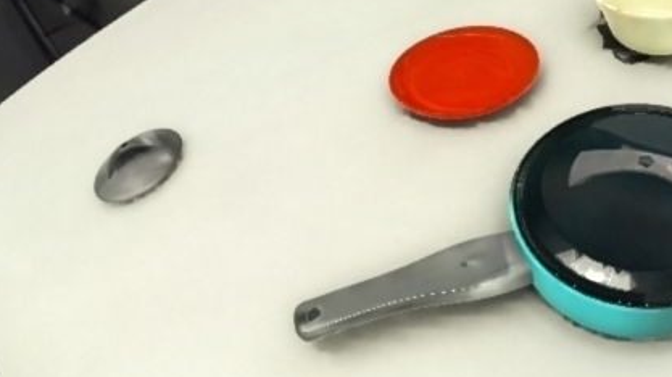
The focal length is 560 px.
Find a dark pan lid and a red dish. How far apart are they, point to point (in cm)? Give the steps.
Dark pan lid: pixel (663, 232), depth ≈ 18.7 cm
Red dish: pixel (476, 78), depth ≈ 33.9 cm
Difference across the image ≈ 8.8 cm
Depth difference = 33.9 − 18.7 = 15.2 cm
Distance = √(difference across the image² + depth difference²) = √(8.8² + 15.2²) = 17.6 cm
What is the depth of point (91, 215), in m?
0.36
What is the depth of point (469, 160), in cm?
29.7
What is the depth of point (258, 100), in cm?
40.4
